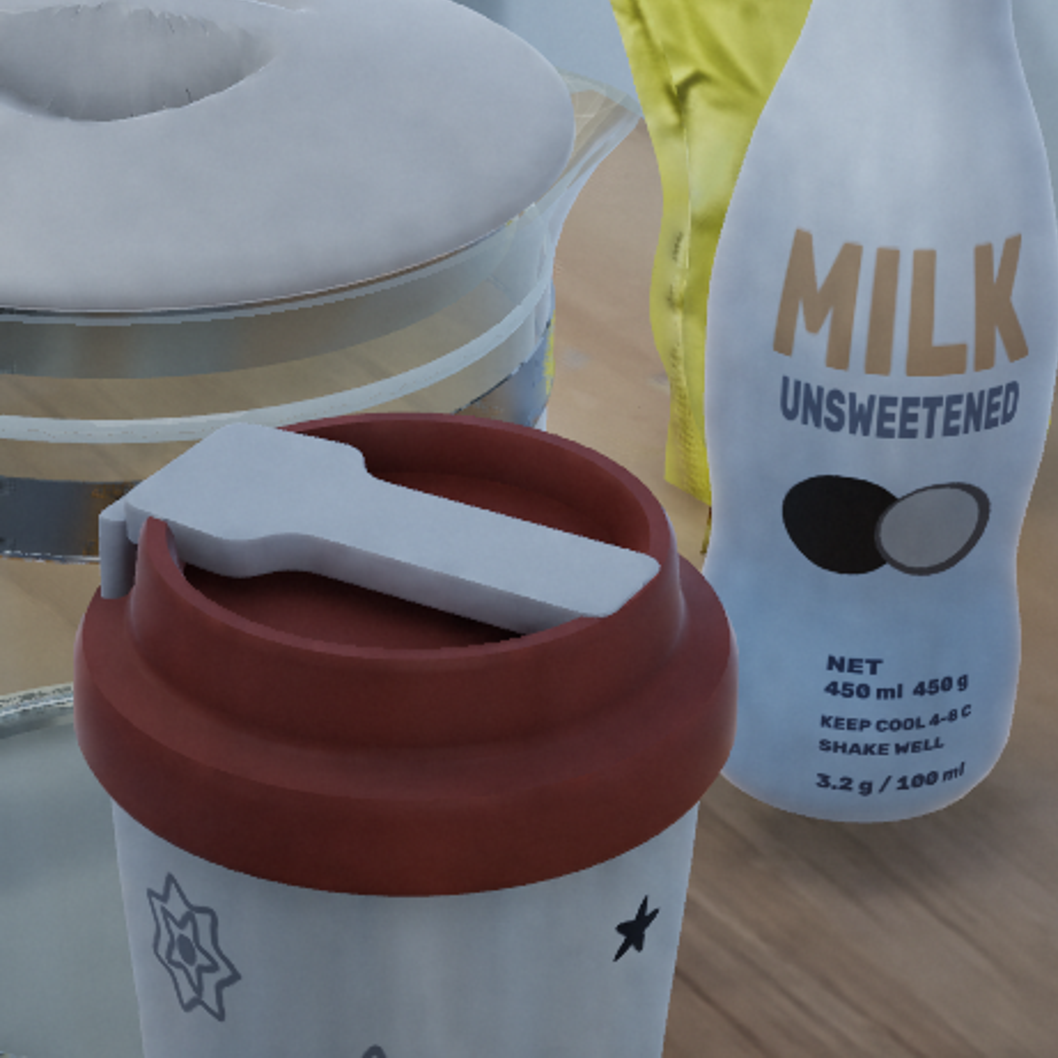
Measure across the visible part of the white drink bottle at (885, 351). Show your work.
True size ≈ 6.7 cm
Endpoints: (705, 350), (1057, 353)
Apparent size = √((1057 − 705)² + (353 − 350)²) = 352 px
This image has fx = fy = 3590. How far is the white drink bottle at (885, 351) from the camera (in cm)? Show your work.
Distance from the camera = focal length × true size / apparent size = 3590 × 6.7 / 352 = 68.3 cm
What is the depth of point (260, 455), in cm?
47.6
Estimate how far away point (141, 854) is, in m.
0.458
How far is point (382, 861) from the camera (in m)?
0.432
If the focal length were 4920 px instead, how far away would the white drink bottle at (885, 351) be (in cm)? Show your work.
Distance from the camera = focal length × true size / apparent size = 4920 × 6.7 / 352 = 93.6 cm
